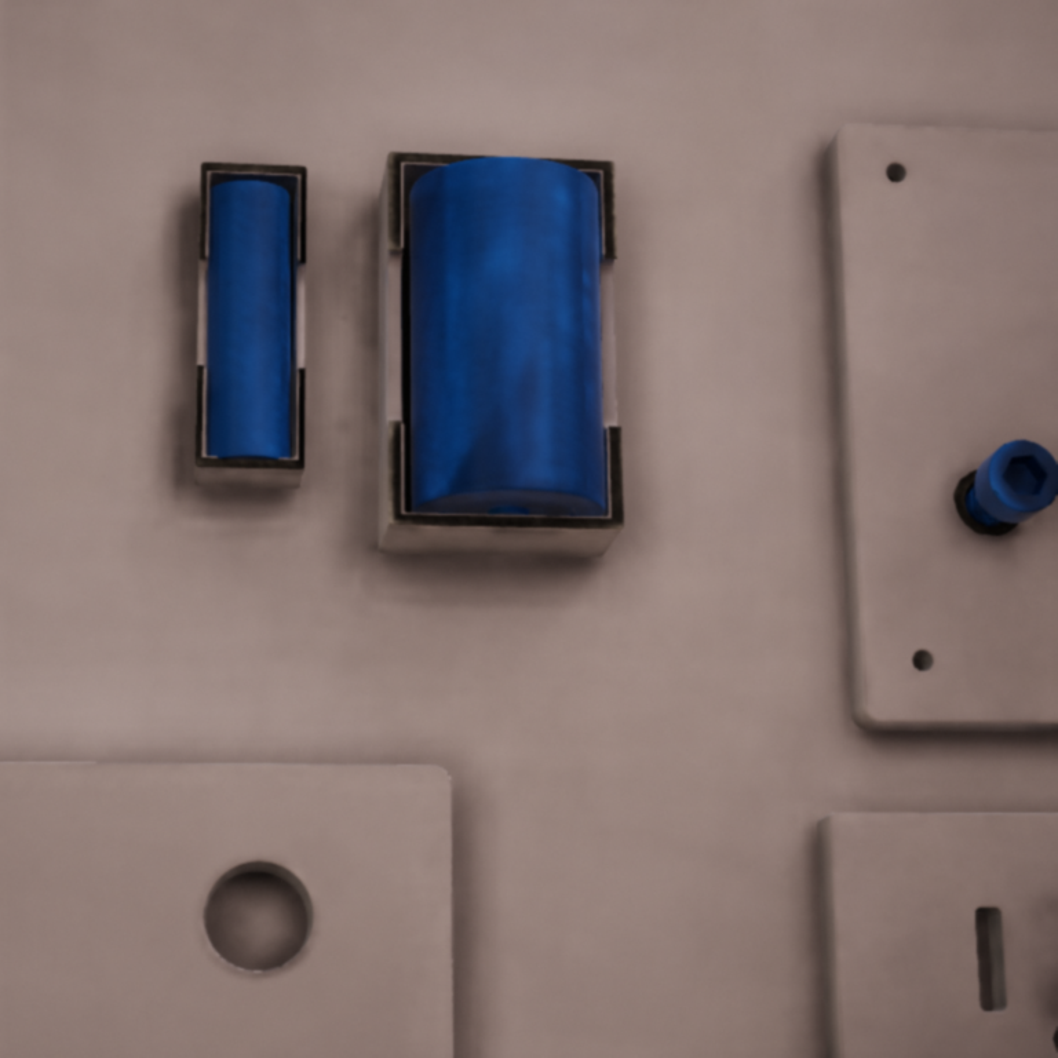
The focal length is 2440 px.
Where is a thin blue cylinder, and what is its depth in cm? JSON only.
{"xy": [250, 360], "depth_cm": 41.1}
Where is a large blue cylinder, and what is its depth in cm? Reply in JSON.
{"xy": [506, 396], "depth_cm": 39.7}
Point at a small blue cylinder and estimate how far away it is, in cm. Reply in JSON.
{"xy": [1018, 496], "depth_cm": 41.1}
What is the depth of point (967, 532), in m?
0.428
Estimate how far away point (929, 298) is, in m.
0.438
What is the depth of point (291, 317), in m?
0.429
